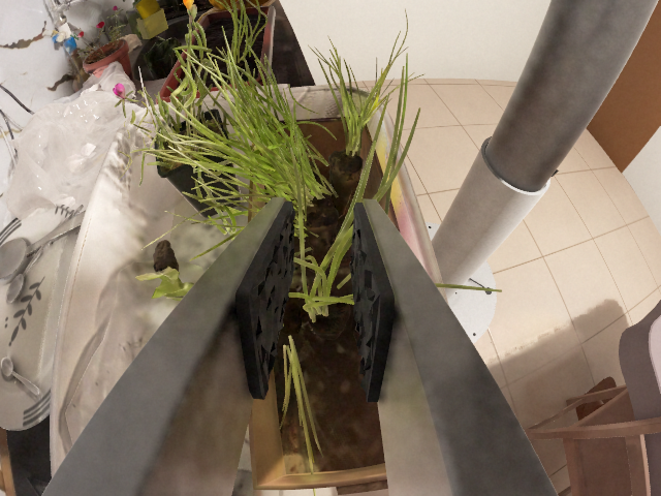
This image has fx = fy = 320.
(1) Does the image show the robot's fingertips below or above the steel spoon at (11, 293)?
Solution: In the image, the robot's fingertips are above the steel spoon at (11, 293).
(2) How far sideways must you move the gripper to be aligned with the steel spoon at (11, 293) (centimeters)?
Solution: 36.9 centimeters left or so.
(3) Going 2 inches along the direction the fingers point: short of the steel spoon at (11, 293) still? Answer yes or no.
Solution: Yes.
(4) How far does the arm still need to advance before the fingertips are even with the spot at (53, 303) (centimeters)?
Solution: Estimated 10.9 centimeters.
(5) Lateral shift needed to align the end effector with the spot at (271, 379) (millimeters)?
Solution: 40 millimeters left to line up with the spot at (271, 379).
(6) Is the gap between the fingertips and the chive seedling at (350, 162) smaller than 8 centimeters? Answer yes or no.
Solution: No.
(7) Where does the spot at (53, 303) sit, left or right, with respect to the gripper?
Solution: Left, no doubt.
